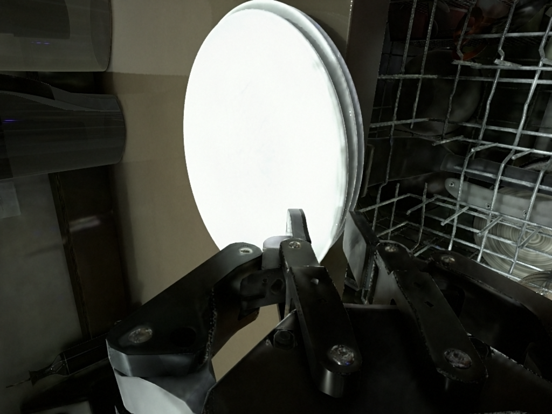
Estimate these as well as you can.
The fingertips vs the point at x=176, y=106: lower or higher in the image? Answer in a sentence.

The fingertips are lower in the image.

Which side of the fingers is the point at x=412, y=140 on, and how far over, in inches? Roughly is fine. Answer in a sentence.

The lateral shift required before the jaws line up with the point at x=412, y=140 is 7in right.

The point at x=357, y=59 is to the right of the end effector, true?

Yes

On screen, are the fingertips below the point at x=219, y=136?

Yes.

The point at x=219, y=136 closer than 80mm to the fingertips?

No

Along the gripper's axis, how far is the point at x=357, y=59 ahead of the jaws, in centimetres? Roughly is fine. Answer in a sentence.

The point at x=357, y=59 lies ahead of the gripper tips, along the gripper axis, by 9cm.

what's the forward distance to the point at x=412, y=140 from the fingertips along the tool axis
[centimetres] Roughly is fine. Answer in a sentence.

The forward offset of the point at x=412, y=140 from the gripper's fingertips along the tool axis is 32cm.

